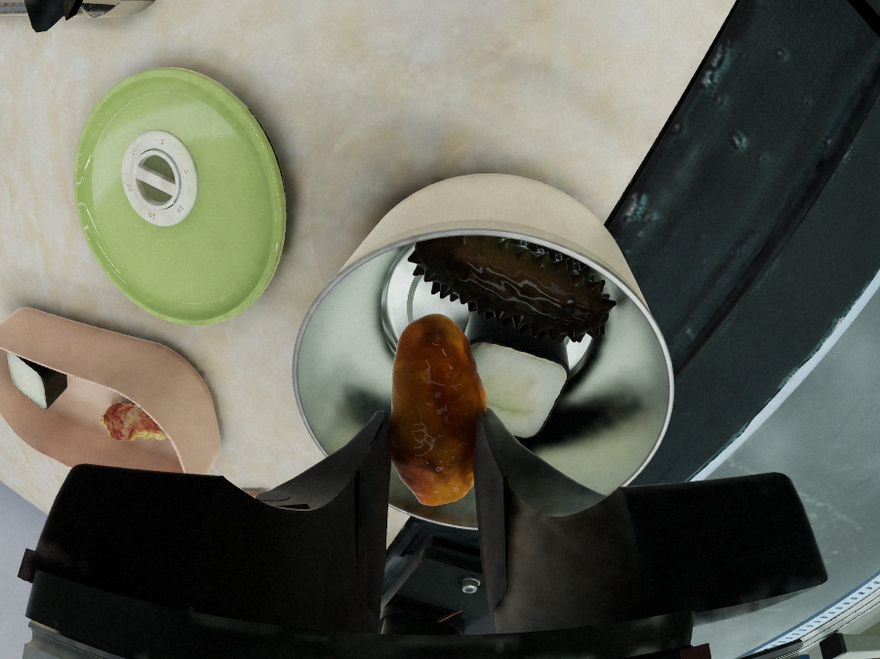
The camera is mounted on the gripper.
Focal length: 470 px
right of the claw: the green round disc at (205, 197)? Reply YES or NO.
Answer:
NO.
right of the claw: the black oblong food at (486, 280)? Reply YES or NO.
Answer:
YES.
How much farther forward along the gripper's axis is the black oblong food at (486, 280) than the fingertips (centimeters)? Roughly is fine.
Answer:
It's 3 centimeters.
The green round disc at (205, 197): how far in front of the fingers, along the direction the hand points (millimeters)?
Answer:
74 millimeters or so.
